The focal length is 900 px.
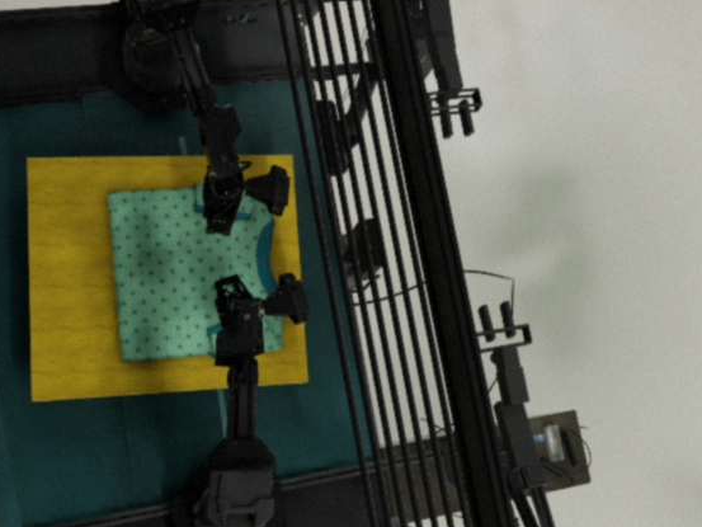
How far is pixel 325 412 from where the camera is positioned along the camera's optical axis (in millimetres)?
1833

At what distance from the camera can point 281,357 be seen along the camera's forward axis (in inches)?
68.77

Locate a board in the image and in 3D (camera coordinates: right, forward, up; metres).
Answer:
(62, 269), at (-0.538, 1.714, -0.013)

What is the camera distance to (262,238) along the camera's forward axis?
5.863 feet

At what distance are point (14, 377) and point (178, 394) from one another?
1.006 feet

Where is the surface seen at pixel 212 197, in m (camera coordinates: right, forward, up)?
(-0.249, 1.643, 0.119)

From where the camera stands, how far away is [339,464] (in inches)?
71.43

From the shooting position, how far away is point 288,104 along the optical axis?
196.4cm

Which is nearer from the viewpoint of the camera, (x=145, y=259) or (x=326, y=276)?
(x=326, y=276)

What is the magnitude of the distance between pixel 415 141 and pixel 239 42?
2.707 ft

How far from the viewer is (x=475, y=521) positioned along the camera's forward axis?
48.47 inches

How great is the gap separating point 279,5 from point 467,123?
0.872 m

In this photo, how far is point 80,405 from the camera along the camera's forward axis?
1758 mm

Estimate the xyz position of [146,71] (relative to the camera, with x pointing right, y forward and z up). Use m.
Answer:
(-0.400, 1.801, 0.375)

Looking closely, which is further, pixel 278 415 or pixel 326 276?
pixel 278 415

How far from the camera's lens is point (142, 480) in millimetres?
1746

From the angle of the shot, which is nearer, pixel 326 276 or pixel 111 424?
pixel 326 276

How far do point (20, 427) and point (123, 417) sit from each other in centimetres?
18.7
